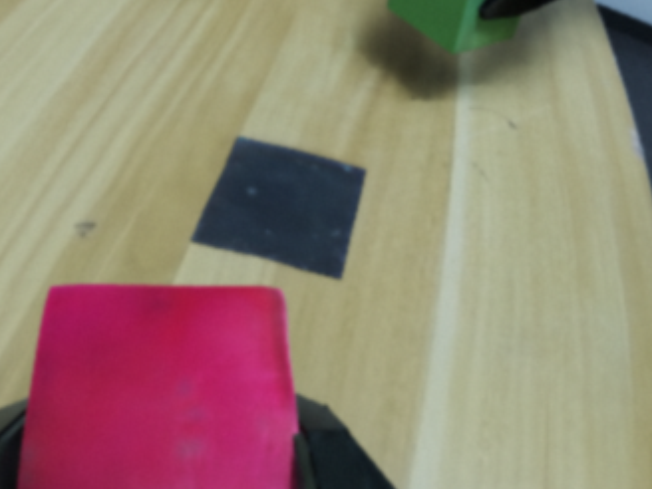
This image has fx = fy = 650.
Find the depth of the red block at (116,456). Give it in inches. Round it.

3 inches

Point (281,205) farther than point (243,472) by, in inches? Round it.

5 inches

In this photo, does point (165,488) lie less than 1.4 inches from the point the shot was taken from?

no

